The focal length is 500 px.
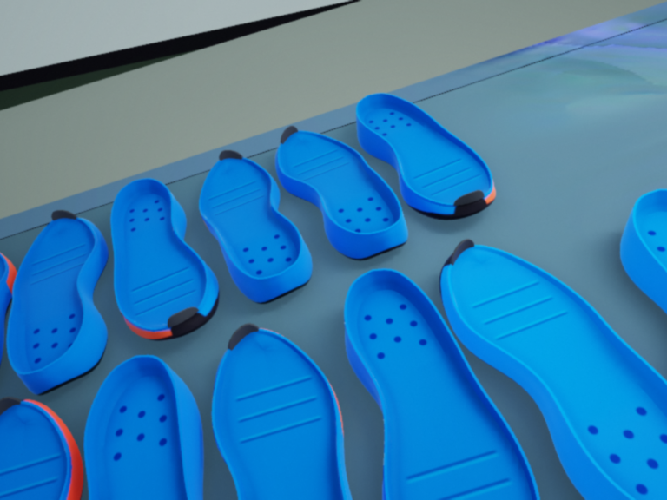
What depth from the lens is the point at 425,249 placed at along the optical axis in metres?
0.47

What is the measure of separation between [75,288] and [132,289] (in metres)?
0.06

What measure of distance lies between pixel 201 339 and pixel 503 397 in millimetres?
249

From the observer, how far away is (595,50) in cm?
68.8

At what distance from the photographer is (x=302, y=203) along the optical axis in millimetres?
551

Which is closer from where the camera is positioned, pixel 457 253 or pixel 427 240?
pixel 457 253

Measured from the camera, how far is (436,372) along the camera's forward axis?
346 mm

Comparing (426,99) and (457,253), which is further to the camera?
(426,99)

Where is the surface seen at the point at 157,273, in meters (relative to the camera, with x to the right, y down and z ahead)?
(-0.173, 0.023, 0.481)

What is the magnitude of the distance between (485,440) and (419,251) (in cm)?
19.4

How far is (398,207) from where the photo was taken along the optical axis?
1.515 feet

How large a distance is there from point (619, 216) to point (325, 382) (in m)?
0.31

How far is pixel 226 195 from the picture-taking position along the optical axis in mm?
561

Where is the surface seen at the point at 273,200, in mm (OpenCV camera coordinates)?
(-64, -52, 520)

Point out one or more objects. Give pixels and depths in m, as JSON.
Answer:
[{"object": "sole", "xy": [251, 197], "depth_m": 0.550}]

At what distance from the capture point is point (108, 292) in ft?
1.64

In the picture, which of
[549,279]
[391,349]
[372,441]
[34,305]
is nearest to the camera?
[372,441]

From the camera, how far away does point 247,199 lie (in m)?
0.55
